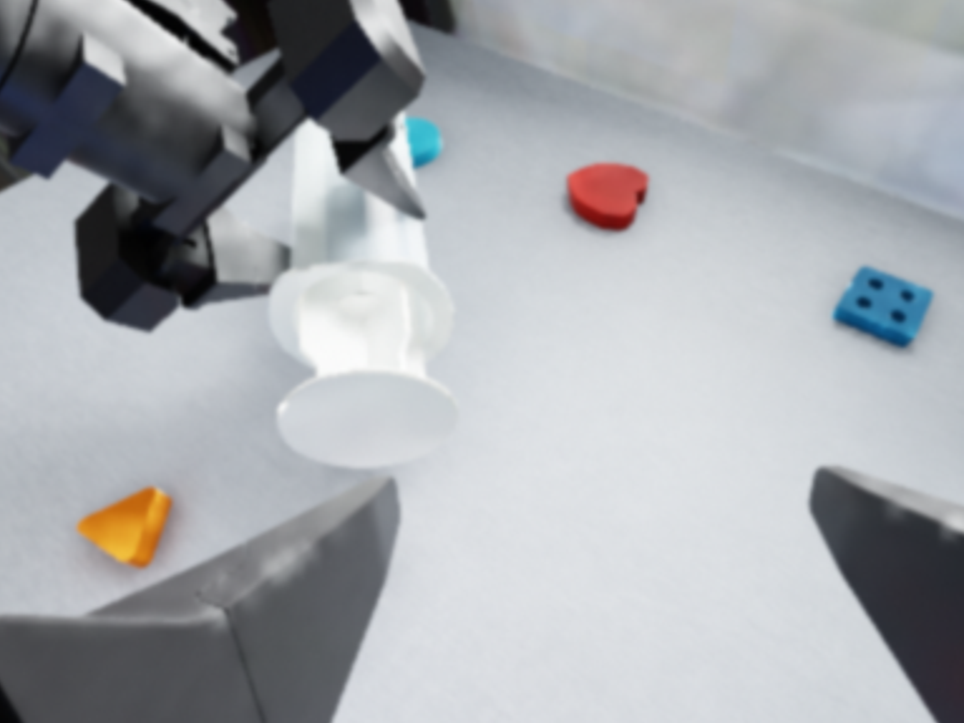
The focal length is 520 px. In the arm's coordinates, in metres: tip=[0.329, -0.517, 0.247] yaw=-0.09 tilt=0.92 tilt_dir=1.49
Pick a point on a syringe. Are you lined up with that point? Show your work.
Syringe: at (361, 416)
Where the gripper would land, going straight down: (577, 624)
Offset right in the image ≈ -0.088 m
Offset up in the image ≈ 0.068 m
Image right, in the arm's axes = (cos(yaw), sin(yaw)) = (cos(-0.09), sin(-0.09)) = (0.996, -0.090)
Image up, in the arm's axes = (-sin(yaw), cos(yaw)) = (0.090, 0.996)
Move = offset right * image right + offset up * image up = -0.088 * (0.996, -0.090) + 0.068 * (0.090, 0.996) = (-0.082, 0.076) m
New position = tip + move = (0.329, -0.517) + (-0.082, 0.076) = (0.247, -0.441) m
Length of the move = sqrt((-0.082)^2 + 0.076^2) = 0.112 m
Lined up (within 0.02 m)? 0.112 >= 0.02, so no
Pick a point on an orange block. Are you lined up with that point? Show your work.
Orange block: at (137, 545)
Where the gripper would land, going straight down: (577, 624)
Offset right in the image ≈ -0.220 m
Offset up in the image ≈ 0.037 m
Image right, in the arm's axes = (cos(yaw), sin(yaw)) = (cos(-0.09), sin(-0.09)) = (0.996, -0.090)
Image up, in the arm's axes = (-sin(yaw), cos(yaw)) = (0.090, 0.996)
Move = offset right * image right + offset up * image up = -0.220 * (0.996, -0.090) + 0.037 * (0.090, 0.996) = (-0.216, 0.057) m
New position = tip + move = (0.329, -0.517) + (-0.216, 0.057) = (0.113, -0.460) m
Length of the move = sqrt((-0.216)^2 + 0.057^2) = 0.223 m
Lined up (within 0.02 m)? 0.223 >= 0.02, so no
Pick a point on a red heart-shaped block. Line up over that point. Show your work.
Red heart-shaped block: at (600, 207)
Where the gripper would land, going straight down: (577, 624)
Offset right in the image ≈ 0.030 m
Offset up in the image ≈ 0.284 m
Image right, in the arm's axes = (cos(yaw), sin(yaw)) = (cos(-0.09), sin(-0.09)) = (0.996, -0.090)
Image up, in the arm's axes = (-sin(yaw), cos(yaw)) = (0.090, 0.996)
Move = offset right * image right + offset up * image up = 0.030 * (0.996, -0.090) + 0.284 * (0.090, 0.996) = (0.055, 0.280) m
New position = tip + move = (0.329, -0.517) + (0.055, 0.280) = (0.384, -0.237) m
Length of the move = sqrt(0.055^2 + 0.280^2) = 0.285 m
Lined up to begin with (within 0.02 m)? 0.285 >= 0.02, so no
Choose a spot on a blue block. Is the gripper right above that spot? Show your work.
Blue block: at (877, 303)
Where the gripper would land, going straight down: (577, 624)
Offset right in the image ≈ 0.197 m
Offset up in the image ≈ 0.187 m
Image right, in the arm's axes = (cos(yaw), sin(yaw)) = (cos(-0.09), sin(-0.09)) = (0.996, -0.090)
Image up, in the arm's axes = (-sin(yaw), cos(yaw)) = (0.090, 0.996)
Move = offset right * image right + offset up * image up = 0.197 * (0.996, -0.090) + 0.187 * (0.090, 0.996) = (0.213, 0.169) m
New position = tip + move = (0.329, -0.517) + (0.213, 0.169) = (0.542, -0.348) m
Length of the move = sqrt(0.213^2 + 0.169^2) = 0.272 m
Lined up (within 0.02 m)? 0.272 >= 0.02, so no
